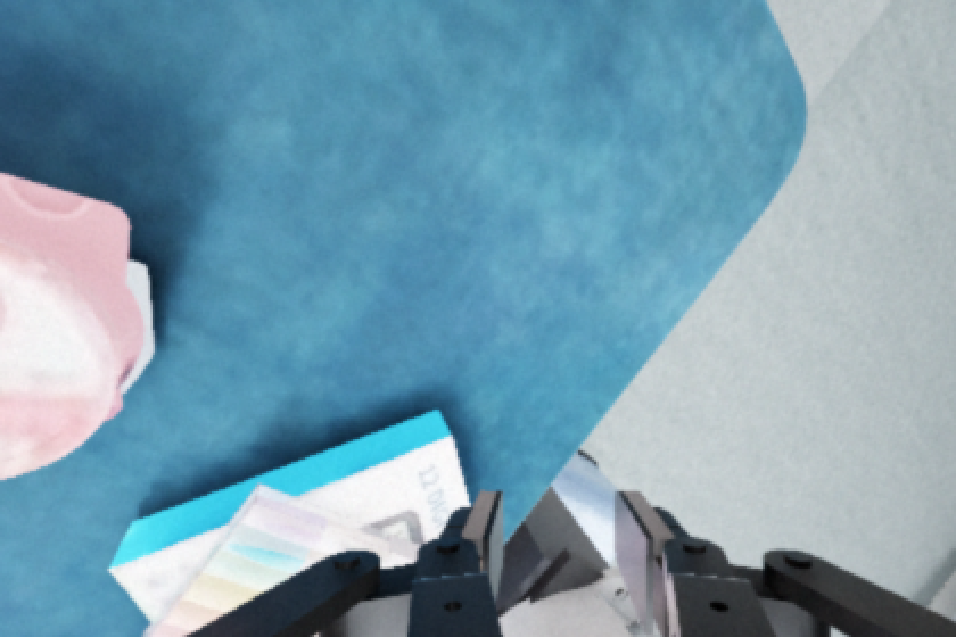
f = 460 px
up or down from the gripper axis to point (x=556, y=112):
up
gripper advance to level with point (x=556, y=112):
0.116 metres
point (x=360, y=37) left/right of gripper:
left
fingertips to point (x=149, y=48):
0.154 metres to the left / 0.166 metres up / 0.049 metres forward
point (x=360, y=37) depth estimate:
0.200 metres
